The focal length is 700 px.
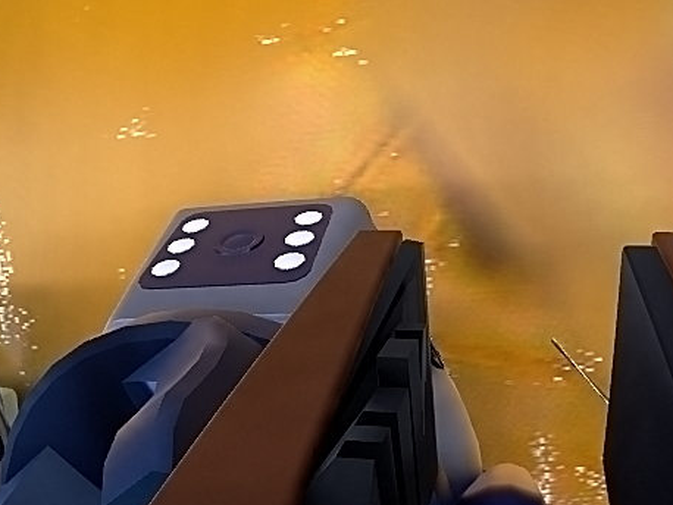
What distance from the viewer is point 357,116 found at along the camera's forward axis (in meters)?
0.235

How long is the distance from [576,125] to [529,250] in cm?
4.6

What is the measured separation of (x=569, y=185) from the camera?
225 mm

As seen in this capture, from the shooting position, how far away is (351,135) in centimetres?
23.6

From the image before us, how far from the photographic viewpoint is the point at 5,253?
272mm

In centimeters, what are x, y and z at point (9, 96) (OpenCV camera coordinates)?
(-13.5, -6.3, 26.0)

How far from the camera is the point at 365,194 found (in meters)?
0.239

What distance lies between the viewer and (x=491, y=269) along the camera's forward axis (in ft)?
0.770

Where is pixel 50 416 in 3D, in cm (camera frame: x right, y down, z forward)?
(-6.1, 3.3, 13.6)

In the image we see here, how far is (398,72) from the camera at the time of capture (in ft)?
0.753

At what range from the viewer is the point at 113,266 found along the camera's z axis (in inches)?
10.34

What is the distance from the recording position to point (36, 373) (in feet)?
0.916

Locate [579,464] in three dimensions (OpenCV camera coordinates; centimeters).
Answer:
(8.9, 8.0, 24.0)

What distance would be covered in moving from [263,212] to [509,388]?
11.4 cm
